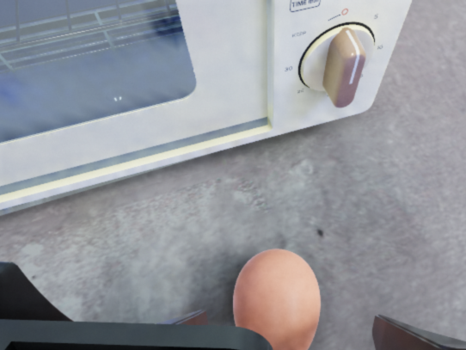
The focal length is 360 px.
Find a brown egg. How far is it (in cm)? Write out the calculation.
Pixel: (261, 285)
Opposite edges: (245, 264), (311, 342)
Span in the image = √((311 - 245)² + (342 - 264)²) = 102 px
True span ≈ 4.7 cm
Depth = focal length · true span / span in the image = 360 · 4.7 / 102 = 16.6 cm
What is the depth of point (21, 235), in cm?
21.2
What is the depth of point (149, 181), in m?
0.23
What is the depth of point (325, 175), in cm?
23.0
